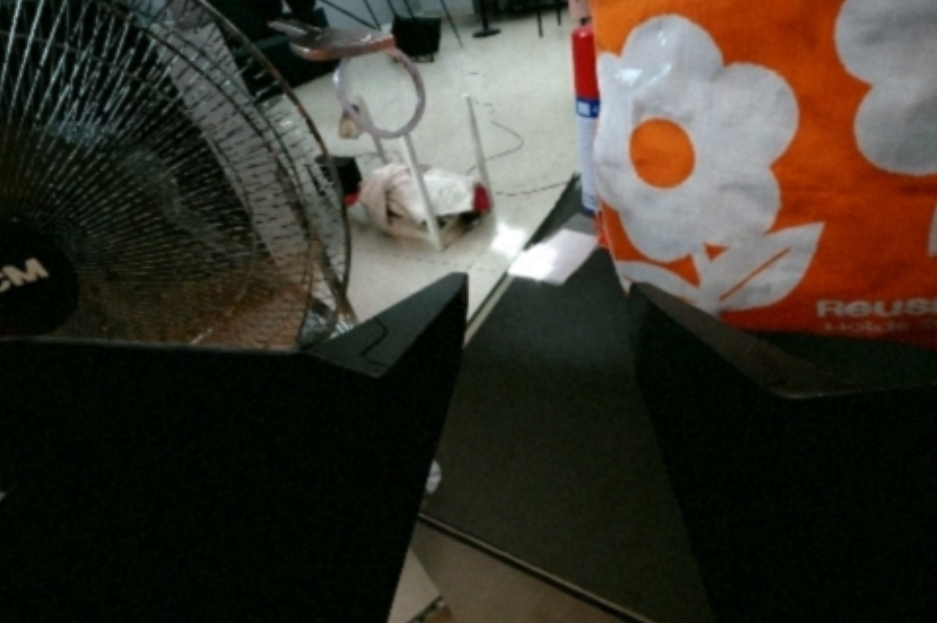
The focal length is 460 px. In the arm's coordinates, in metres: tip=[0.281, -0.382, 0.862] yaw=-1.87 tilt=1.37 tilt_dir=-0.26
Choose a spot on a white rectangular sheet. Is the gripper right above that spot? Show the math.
White rectangular sheet: at (569, 251)
Going straight down, the gripper lands: below the image
Gap right in the image: about 0.013 m
Gap up in the image: about 0.327 m
Image right, in the arm's axes = (cos(yaw), sin(yaw)) = (cos(-1.87), sin(-1.87)) = (-0.295, -0.956)
Image up, in the arm's axes = (-sin(yaw), cos(yaw)) = (0.956, -0.295)
Move = gap right * image right + gap up * image up = 0.013 * (-0.295, -0.956) + 0.327 * (0.956, -0.295) = (0.309, -0.109) m
Goal = tip + move = (0.281, -0.382) + (0.309, -0.109) = (0.590, -0.491) m
Length of the move = sqrt(0.309^2 + (-0.109)^2) = 0.328 m
Lined up (within 0.02 m)? 0.328 >= 0.02, so no
